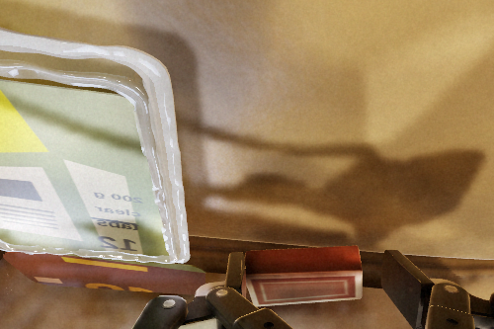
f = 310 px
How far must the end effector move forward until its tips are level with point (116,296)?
13mm
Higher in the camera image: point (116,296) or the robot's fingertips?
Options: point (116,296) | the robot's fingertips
the robot's fingertips
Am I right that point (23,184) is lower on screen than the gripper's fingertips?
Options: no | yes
no
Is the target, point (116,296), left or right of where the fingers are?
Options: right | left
left
